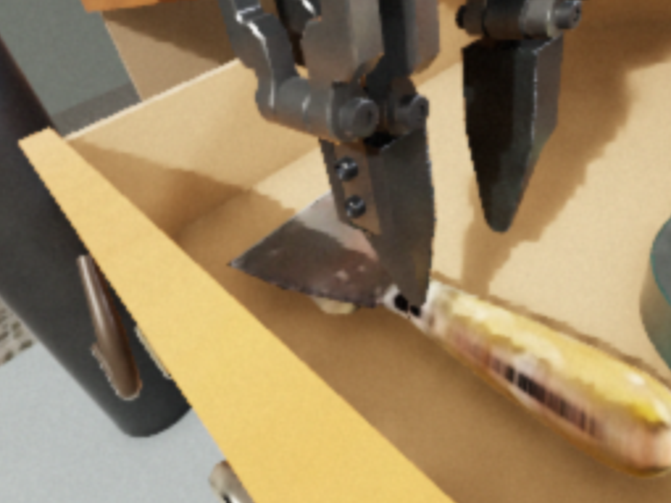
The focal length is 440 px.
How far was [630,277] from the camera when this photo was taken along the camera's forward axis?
17.6cm

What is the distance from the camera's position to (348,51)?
0.196 feet

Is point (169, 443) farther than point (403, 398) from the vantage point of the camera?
Yes

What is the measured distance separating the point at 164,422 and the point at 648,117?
0.557m

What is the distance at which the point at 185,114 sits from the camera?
0.789 ft

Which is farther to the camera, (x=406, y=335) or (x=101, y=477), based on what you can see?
(x=101, y=477)

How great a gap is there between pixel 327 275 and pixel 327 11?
13.8cm

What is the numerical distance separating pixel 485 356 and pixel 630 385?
35 mm

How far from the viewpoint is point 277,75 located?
7.9cm

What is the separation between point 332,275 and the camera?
7.44 inches

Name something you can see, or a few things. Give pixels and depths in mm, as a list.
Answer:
- wooden handled scraper (577, 377): 128 mm

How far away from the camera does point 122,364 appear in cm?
15.0

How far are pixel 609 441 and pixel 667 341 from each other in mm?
45

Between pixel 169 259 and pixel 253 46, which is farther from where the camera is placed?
pixel 169 259

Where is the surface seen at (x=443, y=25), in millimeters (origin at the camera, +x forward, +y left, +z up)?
(357, -86, 190)

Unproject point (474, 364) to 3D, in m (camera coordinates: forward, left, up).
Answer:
(0.145, -0.042, -0.034)

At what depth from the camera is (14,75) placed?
32.6 centimetres

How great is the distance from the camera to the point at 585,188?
22.0 centimetres
